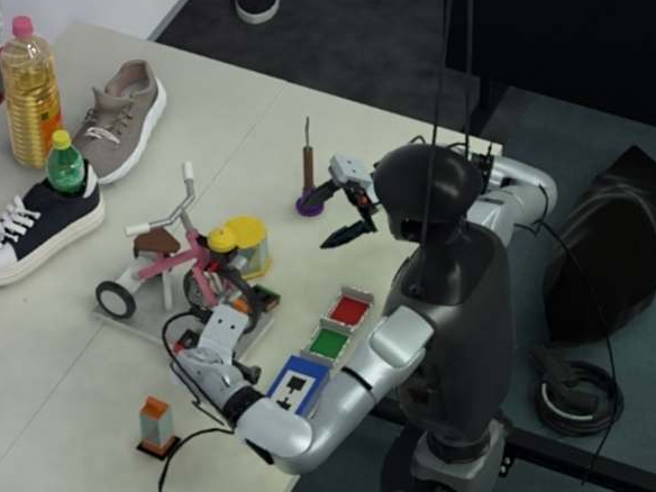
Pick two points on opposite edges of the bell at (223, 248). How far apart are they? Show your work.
Physical size ~ 6.4 cm
Opposite edges: (221, 227), (226, 268)
Size in the image = sqrt((226 - 221)**2 + (268 - 227)**2) = 41 px
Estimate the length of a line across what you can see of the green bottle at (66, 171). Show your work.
Physical size ~ 5.7 cm
Opposite edges: (47, 174), (83, 170)
Size in the image = sqrt((83 - 47)**2 + (174 - 170)**2) = 36 px
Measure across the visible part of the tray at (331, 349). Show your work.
Physical size ~ 6.0 cm
Opposite edges: (321, 316), (354, 336)
Size in the image = sqrt((354 - 321)**2 + (336 - 316)**2) = 39 px
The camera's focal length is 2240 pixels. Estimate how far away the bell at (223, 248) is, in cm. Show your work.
Depth = focal length * physical size / size in the image = 2240 * 6.4 / 41 = 349.7 cm
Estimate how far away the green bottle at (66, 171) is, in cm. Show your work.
Depth = focal length * physical size / size in the image = 2240 * 5.7 / 36 = 354.7 cm
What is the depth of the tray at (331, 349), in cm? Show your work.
Depth = focal length * physical size / size in the image = 2240 * 6.0 / 39 = 344.6 cm
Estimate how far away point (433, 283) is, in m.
3.040
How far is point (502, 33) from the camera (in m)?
4.808
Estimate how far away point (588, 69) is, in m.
4.768
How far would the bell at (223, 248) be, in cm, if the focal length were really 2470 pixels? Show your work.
Depth = focal length * physical size / size in the image = 2470 * 6.4 / 41 = 385.6 cm
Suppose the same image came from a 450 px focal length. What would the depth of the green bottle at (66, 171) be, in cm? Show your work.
Depth = focal length * physical size / size in the image = 450 * 5.7 / 36 = 71.2 cm
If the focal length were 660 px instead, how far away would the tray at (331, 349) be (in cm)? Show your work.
Depth = focal length * physical size / size in the image = 660 * 6.0 / 39 = 101.5 cm
